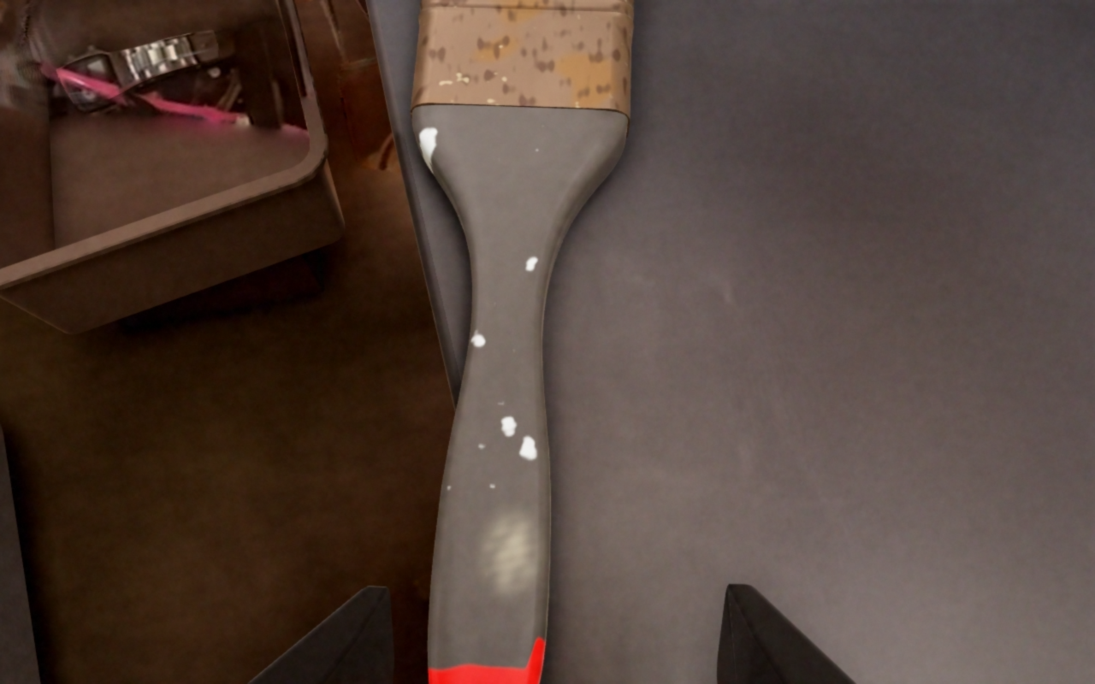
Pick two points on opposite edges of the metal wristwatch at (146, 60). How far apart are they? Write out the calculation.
Physical span ≈ 10.2 cm
Edge pixels: (65, 88), (216, 38)
Span in the image = sqrt((216 - 65)^2 + (88 - 38)^2) = 159 px
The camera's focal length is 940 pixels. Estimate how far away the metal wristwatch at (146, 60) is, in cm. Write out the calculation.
Distance = focal length * physical span / span in the image = 940 * 10.2 / 159 = 60.3 cm
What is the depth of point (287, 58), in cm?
62.7
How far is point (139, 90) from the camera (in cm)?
61.9
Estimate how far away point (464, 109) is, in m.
0.167
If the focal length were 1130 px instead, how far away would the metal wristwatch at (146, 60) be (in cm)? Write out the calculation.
Distance = focal length * physical span / span in the image = 1130 * 10.2 / 159 = 72.5 cm
